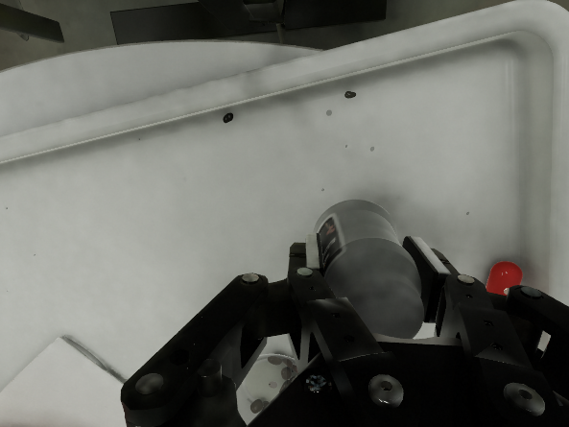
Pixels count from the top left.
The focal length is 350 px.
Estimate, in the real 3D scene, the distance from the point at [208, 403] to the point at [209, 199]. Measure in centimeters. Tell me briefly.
Taking depth into account, the point at [208, 403] and the point at [209, 199] are 15.2 centimeters apart.
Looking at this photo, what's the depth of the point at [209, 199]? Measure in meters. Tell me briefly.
The point at [209, 199] has a depth from the camera of 0.218 meters.
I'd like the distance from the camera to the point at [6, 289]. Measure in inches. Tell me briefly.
Seen from the camera, the point at [6, 289] lies at a depth of 9.7 inches.
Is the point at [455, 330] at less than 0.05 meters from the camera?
No
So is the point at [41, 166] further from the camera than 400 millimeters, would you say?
No
